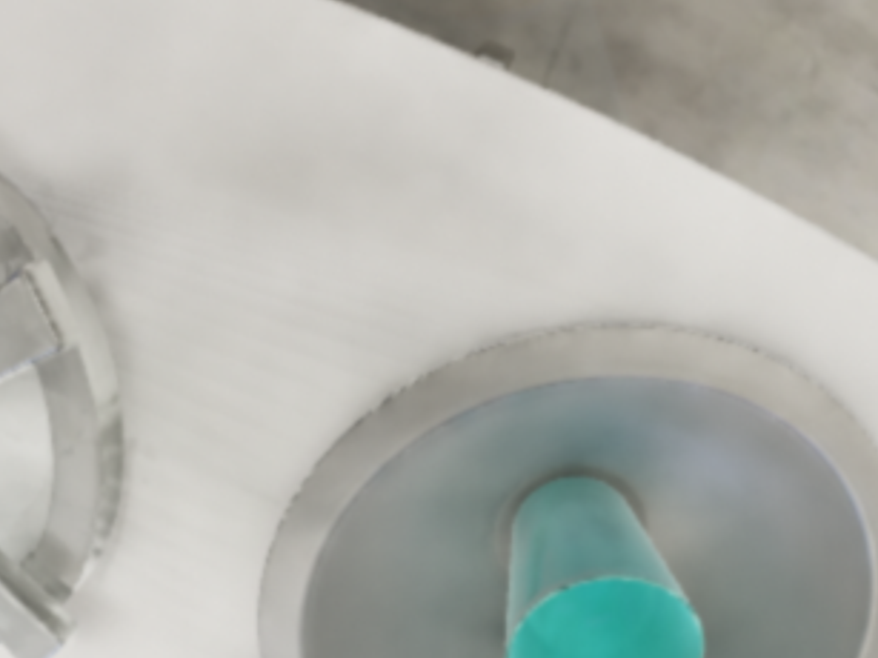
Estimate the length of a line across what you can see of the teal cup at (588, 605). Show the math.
Real size ≈ 4.3 cm
Edges: (509, 605), (691, 605)
Apparent size = 691 − 509 = 182 px
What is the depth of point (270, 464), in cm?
16.8
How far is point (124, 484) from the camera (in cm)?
16.7
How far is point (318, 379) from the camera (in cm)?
16.4
